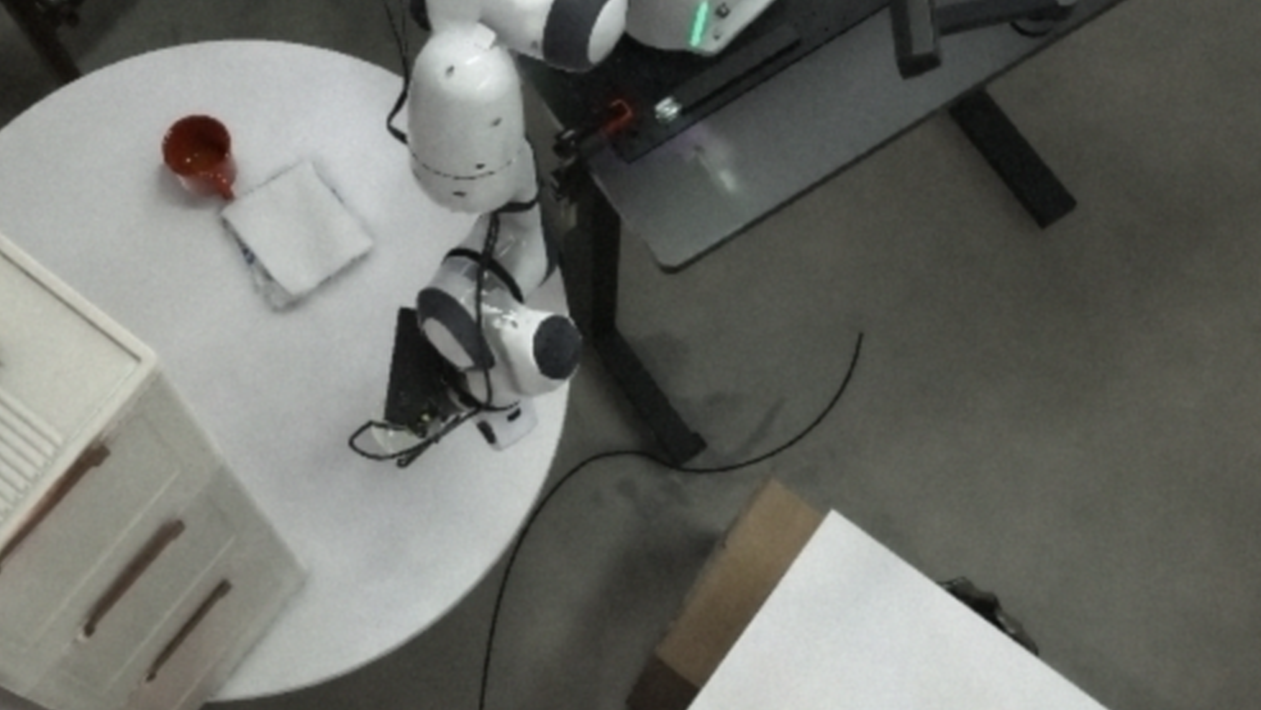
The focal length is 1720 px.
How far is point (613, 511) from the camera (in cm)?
295.0
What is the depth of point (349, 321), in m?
2.263
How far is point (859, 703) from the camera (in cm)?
210.7
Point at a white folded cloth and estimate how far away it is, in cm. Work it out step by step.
Pixel: (285, 244)
Endpoints: (246, 262), (340, 199)
Span in pixels = √((340 - 246)² + (262 - 199)²) = 113 px
Actual span ≈ 15.1 cm
Depth = focal length × actual span / span in pixels = 1720 × 15.1 / 113 = 229.8 cm
